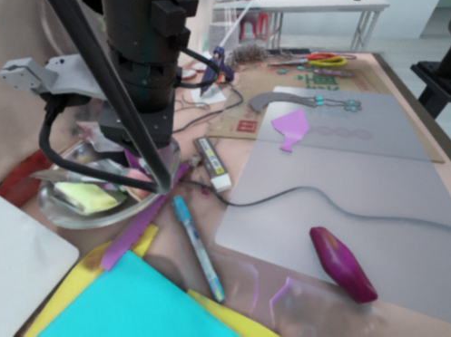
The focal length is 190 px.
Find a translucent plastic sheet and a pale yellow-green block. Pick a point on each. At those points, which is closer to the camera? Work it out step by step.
Translucent plastic sheet: at (388, 188), depth ≈ 25.2 cm
Pale yellow-green block: at (95, 197), depth ≈ 22.5 cm
Depths: 22.5 < 25.2
Closer: pale yellow-green block
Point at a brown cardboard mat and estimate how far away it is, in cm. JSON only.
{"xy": [231, 120], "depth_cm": 39.4}
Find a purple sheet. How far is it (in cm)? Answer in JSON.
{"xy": [298, 129], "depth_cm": 35.4}
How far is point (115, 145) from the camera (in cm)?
26.5
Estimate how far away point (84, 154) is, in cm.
28.2
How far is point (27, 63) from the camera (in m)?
0.153
